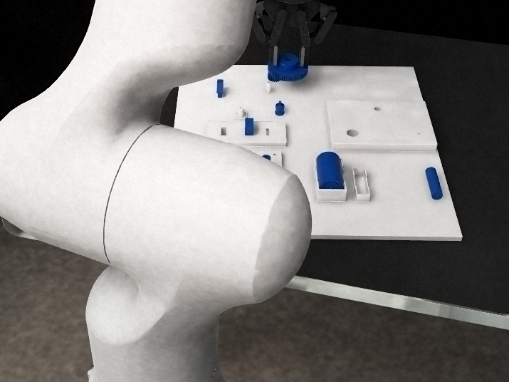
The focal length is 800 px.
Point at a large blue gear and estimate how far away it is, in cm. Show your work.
Position in the image: (285, 63)
Endpoints: (267, 67), (308, 67)
Size in pixels = 308 - 267 = 41 px
True size ≈ 6.2 cm
Distance from the camera = focal length · true size / size in pixels = 800 · 6.2 / 41 = 121.0 cm
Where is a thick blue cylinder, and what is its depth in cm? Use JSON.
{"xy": [328, 159], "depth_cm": 108.1}
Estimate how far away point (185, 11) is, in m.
0.516
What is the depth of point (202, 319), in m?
0.586
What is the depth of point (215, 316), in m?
0.599
